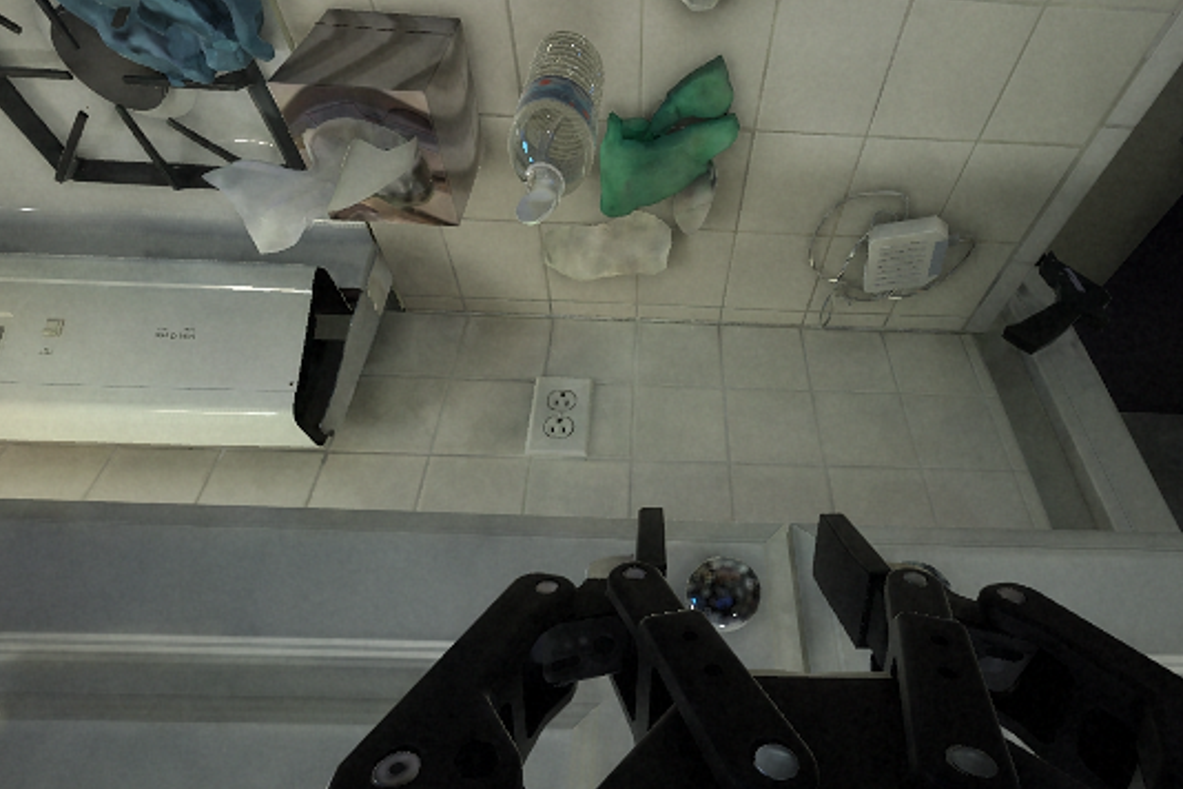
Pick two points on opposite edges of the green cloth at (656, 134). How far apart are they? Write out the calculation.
True span ≈ 11.5 cm
Edges: (607, 123), (726, 150)
Span in pixels = √((726 − 607)² + (150 − 123)²) = 122 px
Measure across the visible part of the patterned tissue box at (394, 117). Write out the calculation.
True span ≈ 16.8 cm
Edges: (281, 112), (480, 121)
Span in pixels = √((480 − 281)² + (121 − 112)²) = 199 px
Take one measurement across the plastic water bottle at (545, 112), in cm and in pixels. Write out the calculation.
True span ≈ 6.1 cm
Edges: (516, 108), (597, 121)
Span in pixels = √((597 − 516)² + (121 − 108)²) = 82 px
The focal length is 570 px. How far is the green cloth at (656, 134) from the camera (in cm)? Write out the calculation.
Depth = focal length × true span / span in pixels = 570 × 11.5 / 122 = 53.7 cm
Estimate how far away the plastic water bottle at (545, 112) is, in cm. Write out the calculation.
Depth = focal length × true span / span in pixels = 570 × 6.1 / 82 = 42.4 cm
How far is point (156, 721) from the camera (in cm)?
19.7
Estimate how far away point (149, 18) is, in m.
0.428
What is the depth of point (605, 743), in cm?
20.5
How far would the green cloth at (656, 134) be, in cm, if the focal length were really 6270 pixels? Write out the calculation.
Depth = focal length × true span / span in pixels = 6270 × 11.5 / 122 = 591.0 cm
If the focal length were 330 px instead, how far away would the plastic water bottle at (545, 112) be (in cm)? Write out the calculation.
Depth = focal length × true span / span in pixels = 330 × 6.1 / 82 = 24.5 cm
